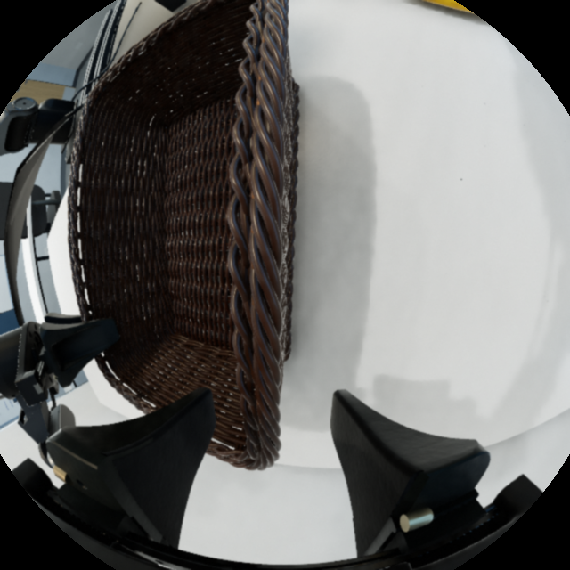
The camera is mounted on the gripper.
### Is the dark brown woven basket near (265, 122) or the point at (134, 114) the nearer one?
the dark brown woven basket near (265, 122)

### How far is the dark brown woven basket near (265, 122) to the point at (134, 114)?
0.195 m

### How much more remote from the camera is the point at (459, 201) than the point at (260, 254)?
0.044 m

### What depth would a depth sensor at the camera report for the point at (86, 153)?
0.120 m

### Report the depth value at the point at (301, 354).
0.179 m

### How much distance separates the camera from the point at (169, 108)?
0.149 m

